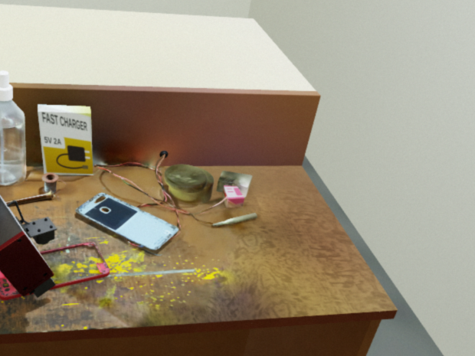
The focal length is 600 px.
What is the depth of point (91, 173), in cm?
105.8
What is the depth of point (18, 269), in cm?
66.0
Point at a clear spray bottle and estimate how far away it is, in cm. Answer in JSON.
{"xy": [12, 152], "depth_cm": 96.5}
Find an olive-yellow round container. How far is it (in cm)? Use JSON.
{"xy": [182, 189], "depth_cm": 99.2}
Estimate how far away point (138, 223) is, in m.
0.945
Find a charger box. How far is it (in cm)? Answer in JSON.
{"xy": [69, 157], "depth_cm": 102.5}
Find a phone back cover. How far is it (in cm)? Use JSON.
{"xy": [129, 228], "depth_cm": 93.3}
